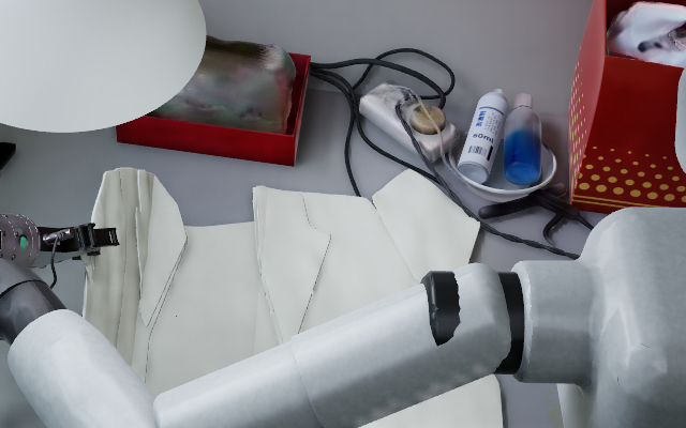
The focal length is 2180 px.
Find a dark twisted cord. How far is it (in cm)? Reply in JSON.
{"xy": [557, 250], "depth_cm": 251.2}
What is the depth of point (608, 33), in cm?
249.1
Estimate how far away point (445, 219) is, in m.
2.523
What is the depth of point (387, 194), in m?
2.543
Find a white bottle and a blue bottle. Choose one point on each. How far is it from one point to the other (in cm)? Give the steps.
White bottle: at (471, 159), depth ≈ 254.6 cm
Blue bottle: at (526, 148), depth ≈ 255.5 cm
Gap in the image plane ≈ 6.7 cm
Depth gap = 255.5 − 254.6 = 0.9 cm
Distance = √(gap in the image plane² + depth gap²) = √(6.7² + 0.9²) = 6.8 cm
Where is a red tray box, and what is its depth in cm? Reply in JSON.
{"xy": [237, 147], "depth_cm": 255.2}
